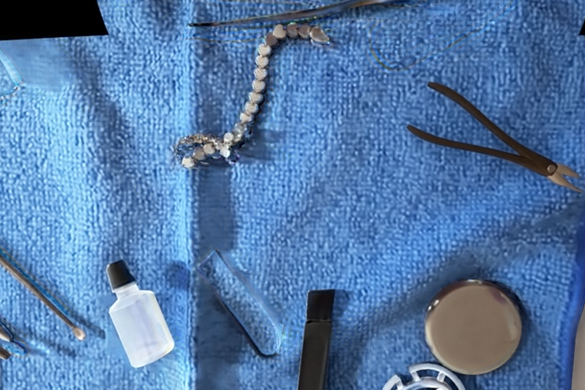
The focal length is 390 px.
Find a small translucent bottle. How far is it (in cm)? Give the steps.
Position in the image: (153, 336)
Endpoints: (125, 288), (155, 360)
Size in the image = sqrt((155 - 125)**2 + (360 - 288)**2) = 78 px
Real size ~ 3.1 cm
Distance = focal length * real size / size in the image = 390 * 3.1 / 78 = 15.5 cm
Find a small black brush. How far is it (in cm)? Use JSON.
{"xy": [324, 308], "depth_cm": 16.4}
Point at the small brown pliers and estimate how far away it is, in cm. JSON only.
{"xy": [536, 159], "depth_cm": 15.7}
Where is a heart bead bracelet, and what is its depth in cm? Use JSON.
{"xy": [261, 76], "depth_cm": 15.9}
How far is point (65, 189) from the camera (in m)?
0.165
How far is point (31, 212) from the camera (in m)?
0.168
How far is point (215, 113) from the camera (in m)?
0.163
